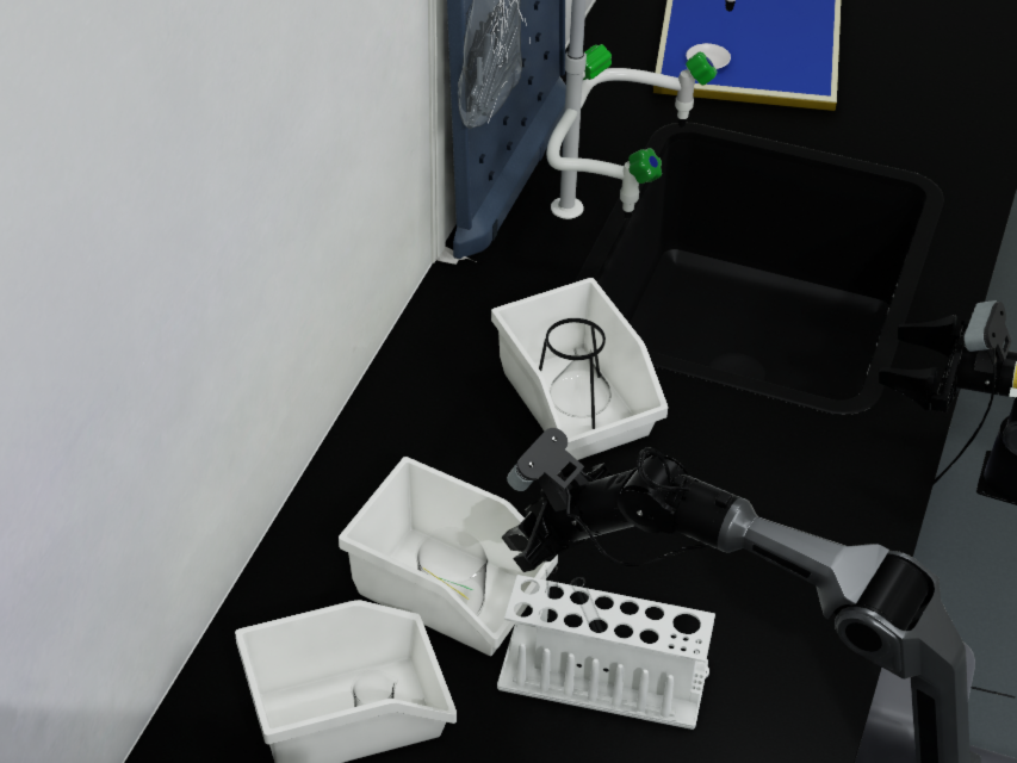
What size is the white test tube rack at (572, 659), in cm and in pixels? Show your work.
Actual span ≈ 24.0 cm
Edge pixels: (512, 633), (709, 672)
Span in the image = √((709 - 512)² + (672 - 633)²) = 201 px
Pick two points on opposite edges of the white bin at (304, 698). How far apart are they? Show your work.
Actual span ≈ 17.6 cm
Edge pixels: (327, 606), (367, 755)
Span in the image = √((367 - 327)² + (755 - 606)²) = 154 px
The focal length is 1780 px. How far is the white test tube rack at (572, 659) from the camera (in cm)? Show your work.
Distance = focal length × actual span / span in the image = 1780 × 24.0 / 201 = 212.5 cm
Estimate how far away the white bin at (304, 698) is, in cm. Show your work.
Distance = focal length × actual span / span in the image = 1780 × 17.6 / 154 = 203.4 cm
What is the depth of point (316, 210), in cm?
217.4
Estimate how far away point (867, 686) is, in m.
2.117
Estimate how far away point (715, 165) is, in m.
2.909
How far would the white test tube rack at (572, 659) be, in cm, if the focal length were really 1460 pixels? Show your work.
Distance = focal length × actual span / span in the image = 1460 × 24.0 / 201 = 174.3 cm
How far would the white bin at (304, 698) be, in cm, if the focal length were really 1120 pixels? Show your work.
Distance = focal length × actual span / span in the image = 1120 × 17.6 / 154 = 128.0 cm
